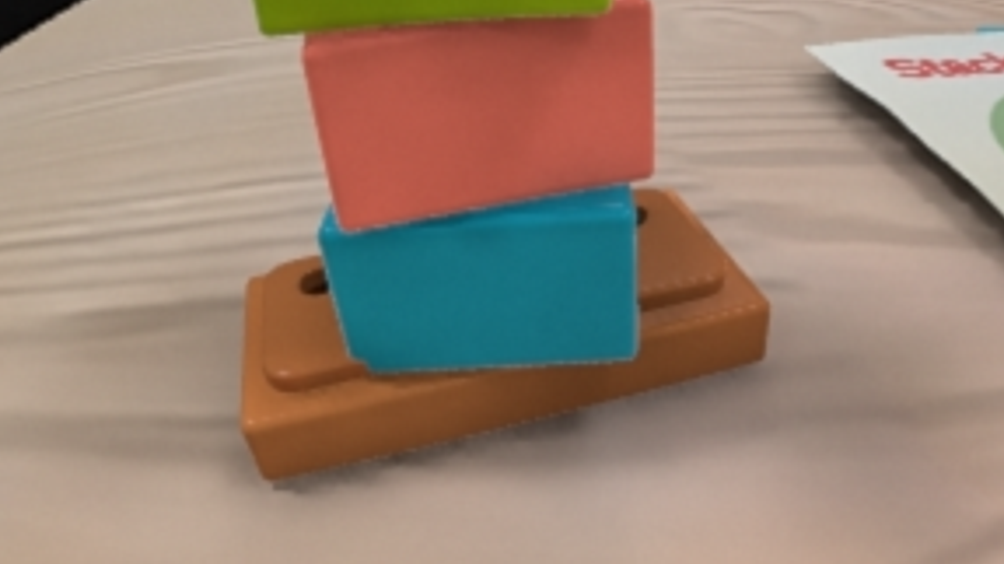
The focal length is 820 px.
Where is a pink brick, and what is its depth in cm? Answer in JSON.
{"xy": [386, 152], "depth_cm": 7.3}
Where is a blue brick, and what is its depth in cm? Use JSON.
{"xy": [456, 317], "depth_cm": 8.5}
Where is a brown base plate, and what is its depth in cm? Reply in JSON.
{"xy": [337, 397], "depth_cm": 8.8}
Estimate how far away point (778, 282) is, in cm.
11.7
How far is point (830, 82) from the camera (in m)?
0.18
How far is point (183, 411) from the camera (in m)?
0.10
